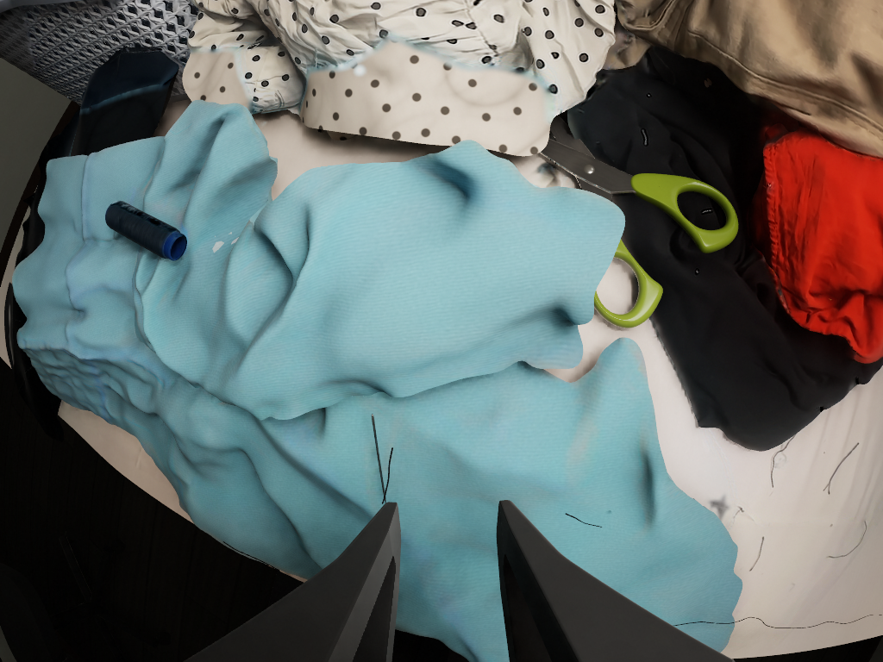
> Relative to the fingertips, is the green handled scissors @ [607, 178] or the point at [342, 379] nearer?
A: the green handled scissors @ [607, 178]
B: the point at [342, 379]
B: the point at [342, 379]
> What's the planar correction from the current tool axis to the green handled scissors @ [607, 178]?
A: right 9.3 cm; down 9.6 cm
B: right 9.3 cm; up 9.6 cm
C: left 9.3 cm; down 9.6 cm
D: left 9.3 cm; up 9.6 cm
B: right 9.3 cm; up 9.6 cm
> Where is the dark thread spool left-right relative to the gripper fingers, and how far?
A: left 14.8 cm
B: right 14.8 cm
A: left 14.8 cm
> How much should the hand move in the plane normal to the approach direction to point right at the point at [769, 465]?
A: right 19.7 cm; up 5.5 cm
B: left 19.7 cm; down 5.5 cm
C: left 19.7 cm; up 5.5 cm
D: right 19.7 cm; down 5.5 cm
D: right 19.7 cm; down 5.5 cm
